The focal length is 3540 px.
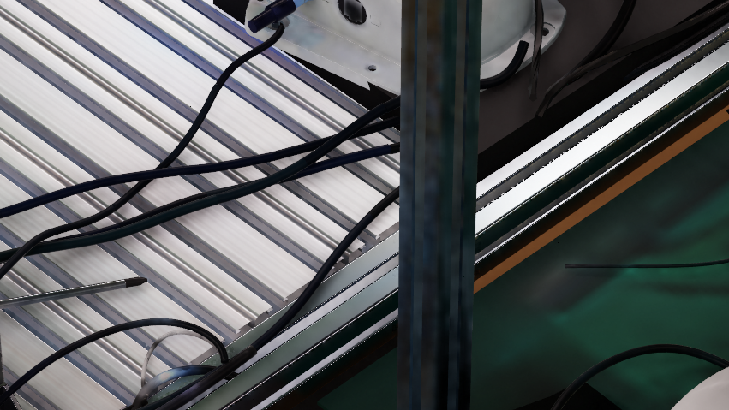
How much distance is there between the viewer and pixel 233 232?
2219mm

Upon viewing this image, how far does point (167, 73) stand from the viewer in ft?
7.651

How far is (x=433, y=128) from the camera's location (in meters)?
1.818

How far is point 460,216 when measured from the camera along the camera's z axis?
1881 mm

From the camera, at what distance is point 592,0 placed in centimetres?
234.9

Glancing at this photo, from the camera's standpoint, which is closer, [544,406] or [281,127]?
[544,406]

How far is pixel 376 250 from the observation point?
2208mm

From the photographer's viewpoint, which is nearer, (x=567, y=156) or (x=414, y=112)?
(x=414, y=112)

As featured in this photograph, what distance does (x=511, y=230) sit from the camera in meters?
2.263

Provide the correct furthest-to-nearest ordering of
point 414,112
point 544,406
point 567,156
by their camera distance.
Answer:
point 567,156
point 544,406
point 414,112

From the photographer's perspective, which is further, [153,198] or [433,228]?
[153,198]

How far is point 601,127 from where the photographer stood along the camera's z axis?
7.585 feet

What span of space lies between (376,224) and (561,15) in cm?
21.4

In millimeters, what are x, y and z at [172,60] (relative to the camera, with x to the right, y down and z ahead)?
(-127, -96, 2342)

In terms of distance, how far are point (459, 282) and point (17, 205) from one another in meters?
0.414

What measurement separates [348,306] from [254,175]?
0.134 metres

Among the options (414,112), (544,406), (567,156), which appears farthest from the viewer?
(567,156)

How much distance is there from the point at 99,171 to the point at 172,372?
20.2cm

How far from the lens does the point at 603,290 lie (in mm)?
2237

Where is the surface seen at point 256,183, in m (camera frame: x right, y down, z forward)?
(-0.068, -0.014, 2.236)

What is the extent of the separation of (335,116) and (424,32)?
19.97 inches

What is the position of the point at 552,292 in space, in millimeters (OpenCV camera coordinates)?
(119, 55, 2236)

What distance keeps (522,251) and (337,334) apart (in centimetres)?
114.0
